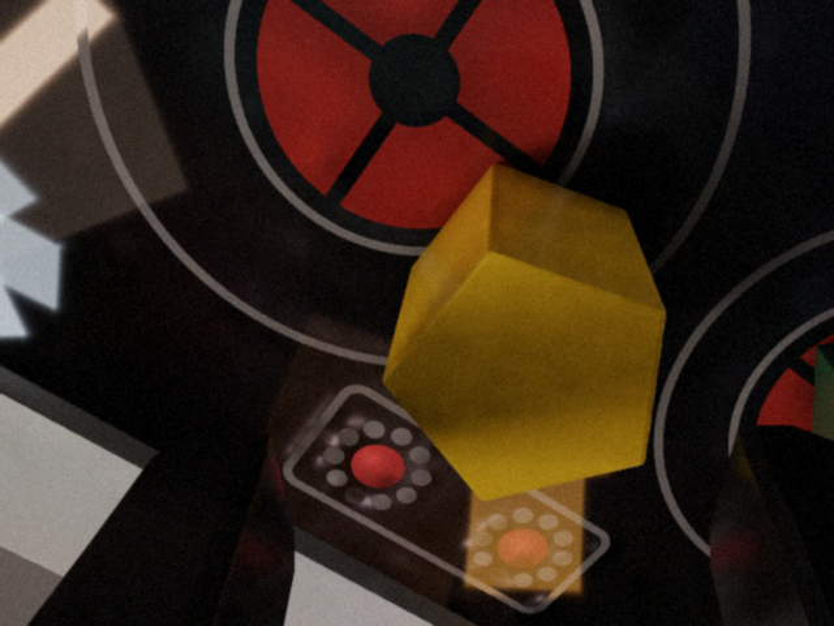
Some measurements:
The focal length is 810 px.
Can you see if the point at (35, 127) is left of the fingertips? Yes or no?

yes

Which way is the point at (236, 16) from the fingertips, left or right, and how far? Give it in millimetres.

About 42 millimetres left, I think.

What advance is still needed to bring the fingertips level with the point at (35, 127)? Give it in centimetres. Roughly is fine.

Roughly 6 centimetres.

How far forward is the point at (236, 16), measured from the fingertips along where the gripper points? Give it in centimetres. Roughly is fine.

Approx. 6 centimetres.

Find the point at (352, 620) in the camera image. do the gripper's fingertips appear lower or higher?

In the camera image, the gripper's fingertips appear higher than the point at (352, 620).

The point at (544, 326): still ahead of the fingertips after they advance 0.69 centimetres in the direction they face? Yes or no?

yes

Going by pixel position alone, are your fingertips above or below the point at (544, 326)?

In the 2D image, the fingertips are below the point at (544, 326).

